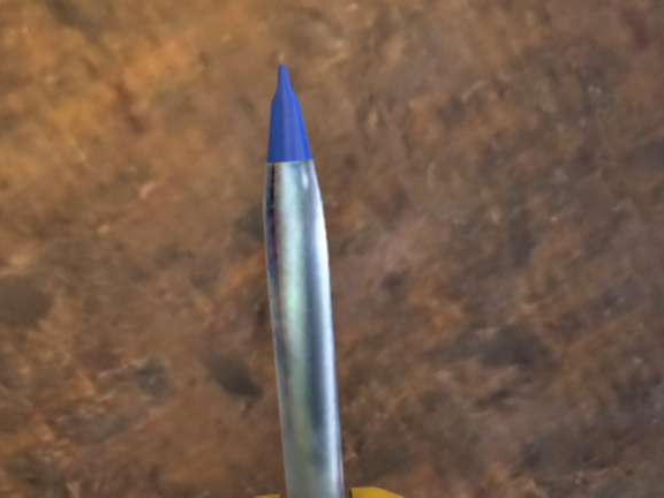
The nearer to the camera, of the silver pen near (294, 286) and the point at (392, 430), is the silver pen near (294, 286).
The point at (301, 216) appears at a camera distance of 7.4 centimeters.
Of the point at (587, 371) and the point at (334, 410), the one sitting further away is the point at (587, 371).
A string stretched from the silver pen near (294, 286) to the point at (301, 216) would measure 1.0 centimeters.
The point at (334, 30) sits 12.0 centimeters from the camera.
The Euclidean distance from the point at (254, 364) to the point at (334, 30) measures 8.0 centimeters.
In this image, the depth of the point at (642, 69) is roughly 13.2 centimeters.
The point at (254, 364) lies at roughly 13.4 centimeters from the camera.
